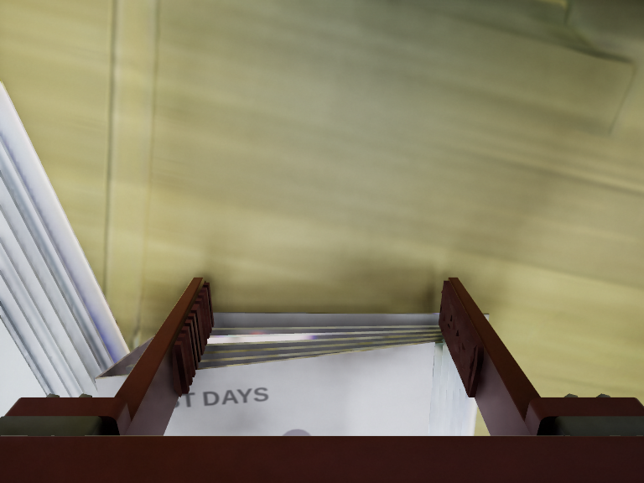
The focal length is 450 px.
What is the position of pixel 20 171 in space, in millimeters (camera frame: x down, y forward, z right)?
(-27, 173, -116)

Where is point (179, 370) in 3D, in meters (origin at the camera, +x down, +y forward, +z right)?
(0.042, 0.146, -0.046)

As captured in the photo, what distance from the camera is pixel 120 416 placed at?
0.348ft

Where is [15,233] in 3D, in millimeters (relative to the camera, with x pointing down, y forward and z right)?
(-3, 174, -119)

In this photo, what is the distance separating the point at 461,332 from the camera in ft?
0.51

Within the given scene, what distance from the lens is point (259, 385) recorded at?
17.1 cm

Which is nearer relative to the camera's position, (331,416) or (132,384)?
(132,384)

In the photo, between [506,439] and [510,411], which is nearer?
[506,439]

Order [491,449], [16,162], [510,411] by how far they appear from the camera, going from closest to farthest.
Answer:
[491,449], [510,411], [16,162]

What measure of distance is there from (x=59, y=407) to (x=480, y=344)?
0.12m

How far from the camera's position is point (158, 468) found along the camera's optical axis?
3.44 inches

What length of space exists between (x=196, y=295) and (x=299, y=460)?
0.10m

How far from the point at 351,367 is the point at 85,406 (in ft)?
0.32

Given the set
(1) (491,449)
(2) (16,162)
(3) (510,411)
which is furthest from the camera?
(2) (16,162)

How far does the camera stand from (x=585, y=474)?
0.09 m

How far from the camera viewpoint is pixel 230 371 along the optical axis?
167 millimetres

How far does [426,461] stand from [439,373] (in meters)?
0.10

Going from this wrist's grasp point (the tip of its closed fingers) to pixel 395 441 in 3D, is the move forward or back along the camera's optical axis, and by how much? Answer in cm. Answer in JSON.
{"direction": "back", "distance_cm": 9.0}

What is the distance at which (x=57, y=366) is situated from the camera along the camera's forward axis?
0.19 metres

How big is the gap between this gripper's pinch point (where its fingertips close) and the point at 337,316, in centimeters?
1.6

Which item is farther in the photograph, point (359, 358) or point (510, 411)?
point (359, 358)

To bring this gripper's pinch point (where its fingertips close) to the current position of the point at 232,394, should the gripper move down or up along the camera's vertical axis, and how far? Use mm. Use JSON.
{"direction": "down", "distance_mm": 34}

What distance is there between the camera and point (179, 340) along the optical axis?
0.15 metres

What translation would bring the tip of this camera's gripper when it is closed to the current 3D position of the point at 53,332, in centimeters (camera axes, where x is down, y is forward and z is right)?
(1.3, 0.4, -11.4)

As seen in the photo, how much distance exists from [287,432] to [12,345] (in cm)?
11.5

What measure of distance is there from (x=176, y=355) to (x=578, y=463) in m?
0.11

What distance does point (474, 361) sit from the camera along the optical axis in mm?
143
